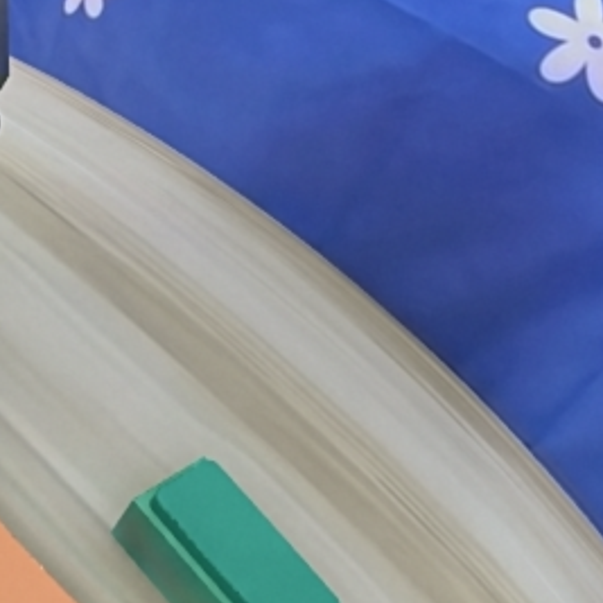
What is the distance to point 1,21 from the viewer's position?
0.321 feet

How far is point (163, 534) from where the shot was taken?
126mm

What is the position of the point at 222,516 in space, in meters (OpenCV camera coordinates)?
(-0.020, 0.057, 0.137)

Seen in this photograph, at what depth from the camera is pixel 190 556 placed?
126mm

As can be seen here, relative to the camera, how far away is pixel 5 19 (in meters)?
0.099

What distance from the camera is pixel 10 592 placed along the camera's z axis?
0.309ft

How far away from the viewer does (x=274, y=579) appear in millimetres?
130

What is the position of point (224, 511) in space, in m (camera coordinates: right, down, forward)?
(-0.020, 0.056, 0.138)

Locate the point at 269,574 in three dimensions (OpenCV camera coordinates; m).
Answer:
(-0.006, 0.071, 0.130)

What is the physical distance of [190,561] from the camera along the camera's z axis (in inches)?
4.91

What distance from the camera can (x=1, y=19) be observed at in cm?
9.8

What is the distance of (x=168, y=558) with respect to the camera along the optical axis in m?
0.127

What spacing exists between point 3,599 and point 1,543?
0.015 m
